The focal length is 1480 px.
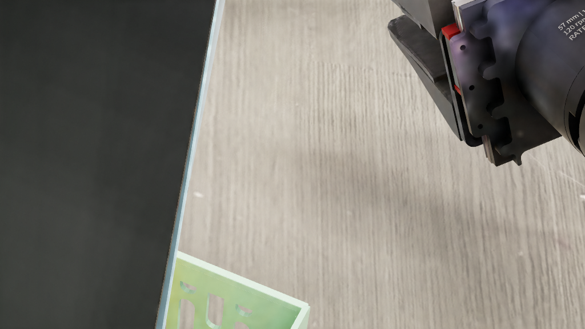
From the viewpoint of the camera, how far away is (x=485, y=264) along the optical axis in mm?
705

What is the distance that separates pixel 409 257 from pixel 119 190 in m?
0.319

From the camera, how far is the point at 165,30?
0.371 m

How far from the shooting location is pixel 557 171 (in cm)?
75.1

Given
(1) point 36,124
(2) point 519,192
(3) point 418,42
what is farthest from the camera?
(2) point 519,192

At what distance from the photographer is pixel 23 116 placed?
0.402m

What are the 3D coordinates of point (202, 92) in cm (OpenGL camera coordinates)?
(-2.3, 1.9, -38.2)

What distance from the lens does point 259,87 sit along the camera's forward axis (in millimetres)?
770

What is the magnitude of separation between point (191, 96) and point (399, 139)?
386 millimetres

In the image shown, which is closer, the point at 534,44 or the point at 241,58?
the point at 534,44

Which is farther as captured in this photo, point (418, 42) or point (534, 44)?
point (418, 42)

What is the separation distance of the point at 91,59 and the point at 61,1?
0.017m

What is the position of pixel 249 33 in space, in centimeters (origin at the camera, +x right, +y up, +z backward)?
(-2.3, 7.0, -79.7)

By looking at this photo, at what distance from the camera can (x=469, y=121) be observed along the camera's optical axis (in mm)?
625

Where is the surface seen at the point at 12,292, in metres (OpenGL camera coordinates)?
(-0.083, -0.038, -0.437)

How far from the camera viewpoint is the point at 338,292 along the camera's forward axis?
0.683 meters

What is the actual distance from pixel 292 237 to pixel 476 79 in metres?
0.136

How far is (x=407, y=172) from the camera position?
0.740m

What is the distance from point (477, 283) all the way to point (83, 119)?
0.340 metres

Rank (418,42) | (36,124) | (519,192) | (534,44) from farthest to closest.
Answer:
1. (519,192)
2. (418,42)
3. (534,44)
4. (36,124)

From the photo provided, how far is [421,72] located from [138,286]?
28.2 centimetres

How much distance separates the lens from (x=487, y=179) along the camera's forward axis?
74.2 cm

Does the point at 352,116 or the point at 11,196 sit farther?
the point at 352,116
